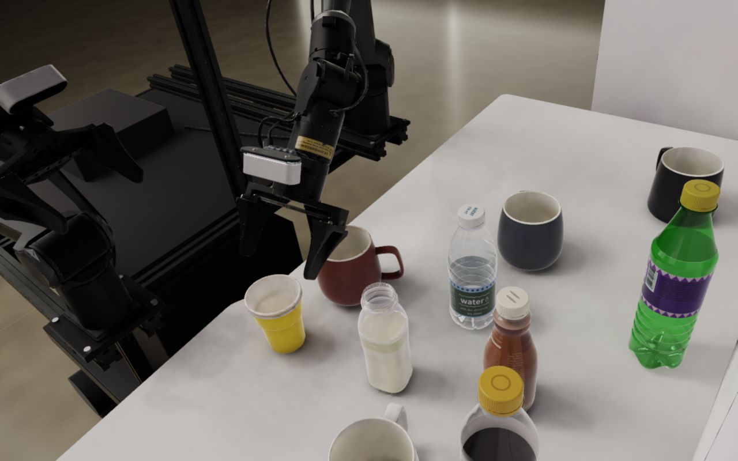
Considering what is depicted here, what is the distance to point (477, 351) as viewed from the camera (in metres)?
0.709

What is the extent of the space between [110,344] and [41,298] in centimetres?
19.9

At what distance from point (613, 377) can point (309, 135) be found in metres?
0.455

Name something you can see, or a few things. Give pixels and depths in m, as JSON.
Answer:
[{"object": "clear water bottle", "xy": [478, 267], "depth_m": 0.664}, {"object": "dark blue mug", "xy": [524, 233], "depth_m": 0.763}, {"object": "yellow cup", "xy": [285, 329], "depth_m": 0.715}, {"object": "green soda bottle", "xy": [673, 302], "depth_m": 0.579}, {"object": "milk bottle", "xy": [377, 305], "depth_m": 0.592}, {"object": "cola bottle", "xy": [500, 424], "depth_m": 0.391}]

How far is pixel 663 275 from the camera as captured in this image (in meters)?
0.568

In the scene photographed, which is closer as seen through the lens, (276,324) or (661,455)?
(661,455)

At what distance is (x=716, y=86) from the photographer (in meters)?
1.015

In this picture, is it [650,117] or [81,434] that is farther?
[81,434]

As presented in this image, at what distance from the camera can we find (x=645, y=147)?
102.2 cm

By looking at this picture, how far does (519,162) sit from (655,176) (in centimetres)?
24.8

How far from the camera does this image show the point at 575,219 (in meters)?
0.887

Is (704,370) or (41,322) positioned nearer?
(704,370)

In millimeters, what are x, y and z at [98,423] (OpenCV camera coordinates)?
(-333, 238, 694)

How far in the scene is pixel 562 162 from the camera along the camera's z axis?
1017 mm

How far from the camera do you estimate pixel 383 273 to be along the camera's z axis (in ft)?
2.661

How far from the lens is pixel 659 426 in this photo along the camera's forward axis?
0.602m

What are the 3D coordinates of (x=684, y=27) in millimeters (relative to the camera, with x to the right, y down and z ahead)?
(566, -364, 1011)

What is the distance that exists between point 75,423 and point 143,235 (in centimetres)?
93.2
